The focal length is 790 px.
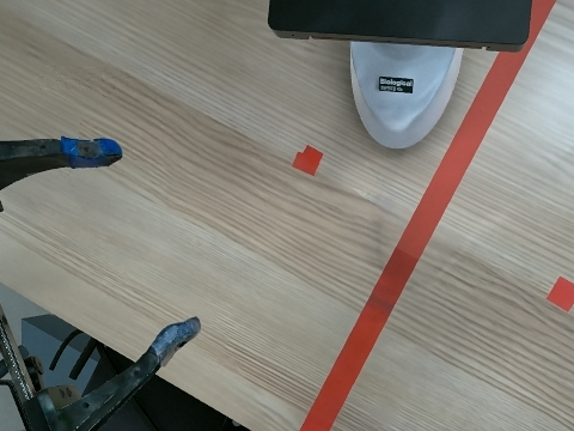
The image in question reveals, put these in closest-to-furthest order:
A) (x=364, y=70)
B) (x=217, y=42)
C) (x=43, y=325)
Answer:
(x=364, y=70) → (x=217, y=42) → (x=43, y=325)

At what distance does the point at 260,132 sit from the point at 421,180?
0.433 ft

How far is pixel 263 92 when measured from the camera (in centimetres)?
62.5

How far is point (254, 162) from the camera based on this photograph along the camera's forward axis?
62.4 cm

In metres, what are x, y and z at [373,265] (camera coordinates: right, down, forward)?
(0.066, 0.038, 0.603)

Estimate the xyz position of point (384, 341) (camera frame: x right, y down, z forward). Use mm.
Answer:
(74, 96, 599)

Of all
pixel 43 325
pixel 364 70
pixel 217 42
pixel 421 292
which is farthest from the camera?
pixel 43 325

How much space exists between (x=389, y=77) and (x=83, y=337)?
3.355 feet

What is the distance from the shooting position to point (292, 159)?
2.028 ft

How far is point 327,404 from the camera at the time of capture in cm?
60.5

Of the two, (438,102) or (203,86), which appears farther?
(203,86)

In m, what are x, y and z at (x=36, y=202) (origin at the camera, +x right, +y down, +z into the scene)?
(-0.206, -0.010, 0.657)

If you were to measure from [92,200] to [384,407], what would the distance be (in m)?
0.285

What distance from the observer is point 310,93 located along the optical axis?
618 mm

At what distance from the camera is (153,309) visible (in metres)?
0.634

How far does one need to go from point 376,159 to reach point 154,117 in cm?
18.2

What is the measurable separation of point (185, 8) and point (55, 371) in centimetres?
87.8

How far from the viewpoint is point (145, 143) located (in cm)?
64.1

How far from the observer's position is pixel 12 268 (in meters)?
0.658

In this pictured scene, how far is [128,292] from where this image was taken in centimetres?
63.9

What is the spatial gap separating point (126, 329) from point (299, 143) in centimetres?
20.4

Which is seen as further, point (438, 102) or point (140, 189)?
point (140, 189)

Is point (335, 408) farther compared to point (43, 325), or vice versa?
point (43, 325)
